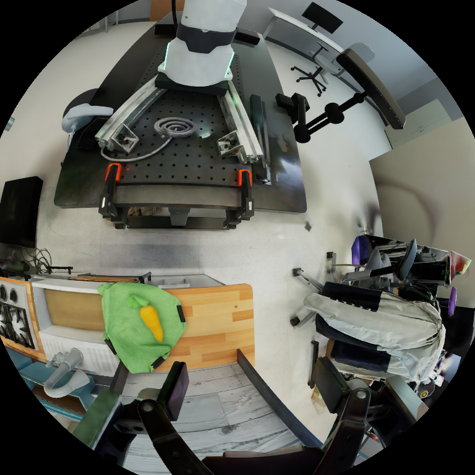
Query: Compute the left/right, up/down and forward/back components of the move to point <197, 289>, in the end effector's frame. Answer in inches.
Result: left by 4.5, then down by 2.1, then forward by 13.2
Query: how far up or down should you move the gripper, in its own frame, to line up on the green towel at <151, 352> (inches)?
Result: down by 8.9
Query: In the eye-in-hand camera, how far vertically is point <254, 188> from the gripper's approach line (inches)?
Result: up by 7.4
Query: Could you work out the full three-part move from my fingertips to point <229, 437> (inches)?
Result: left by 1.0, then down by 10.5, then forward by 2.4
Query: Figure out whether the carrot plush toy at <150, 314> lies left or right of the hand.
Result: left
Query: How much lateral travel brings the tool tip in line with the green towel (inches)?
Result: left by 9.5
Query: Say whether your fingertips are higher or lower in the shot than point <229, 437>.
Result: higher
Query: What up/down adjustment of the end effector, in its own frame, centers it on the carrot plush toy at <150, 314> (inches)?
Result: down by 3.9
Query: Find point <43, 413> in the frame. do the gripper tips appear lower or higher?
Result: higher
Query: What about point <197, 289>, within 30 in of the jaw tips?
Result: yes
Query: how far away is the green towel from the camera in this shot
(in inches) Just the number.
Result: 14.5
